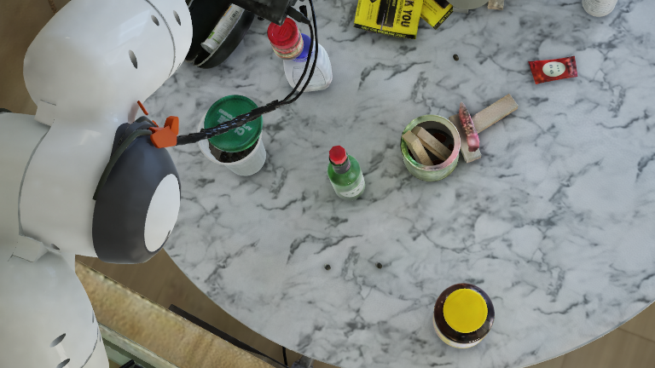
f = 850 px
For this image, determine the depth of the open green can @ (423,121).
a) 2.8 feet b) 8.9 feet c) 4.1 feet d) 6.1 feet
c
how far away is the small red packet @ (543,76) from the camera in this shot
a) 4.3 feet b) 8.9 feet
a
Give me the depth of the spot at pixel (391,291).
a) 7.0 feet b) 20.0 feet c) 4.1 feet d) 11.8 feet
c
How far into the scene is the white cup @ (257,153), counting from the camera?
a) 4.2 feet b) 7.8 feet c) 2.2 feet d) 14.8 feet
a
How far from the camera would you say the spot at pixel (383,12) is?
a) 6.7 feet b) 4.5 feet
b
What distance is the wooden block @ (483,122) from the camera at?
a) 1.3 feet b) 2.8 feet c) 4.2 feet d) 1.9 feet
c
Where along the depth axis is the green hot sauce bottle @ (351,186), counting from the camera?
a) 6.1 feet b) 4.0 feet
b
